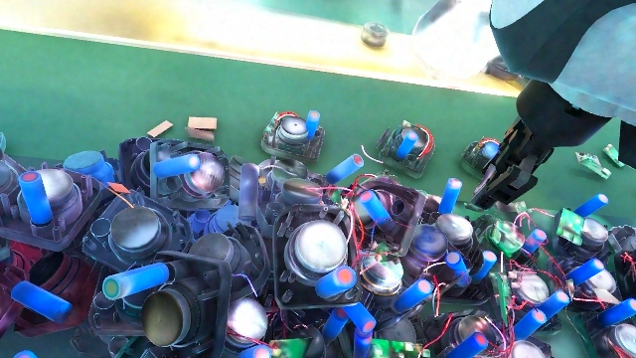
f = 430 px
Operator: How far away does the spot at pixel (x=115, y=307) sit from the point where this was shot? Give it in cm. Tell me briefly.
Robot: 47.7 centimeters.
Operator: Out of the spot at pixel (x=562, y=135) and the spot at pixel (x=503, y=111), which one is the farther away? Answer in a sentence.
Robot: It's the spot at pixel (x=503, y=111).
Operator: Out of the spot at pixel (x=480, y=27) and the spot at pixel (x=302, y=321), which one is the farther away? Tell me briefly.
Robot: Looks like the spot at pixel (x=480, y=27).
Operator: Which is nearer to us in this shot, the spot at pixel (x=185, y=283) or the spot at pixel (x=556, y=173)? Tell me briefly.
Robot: Closer: the spot at pixel (x=185, y=283)
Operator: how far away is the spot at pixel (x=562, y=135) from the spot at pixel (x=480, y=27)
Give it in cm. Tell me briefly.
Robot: Looks like 69.5 centimeters.
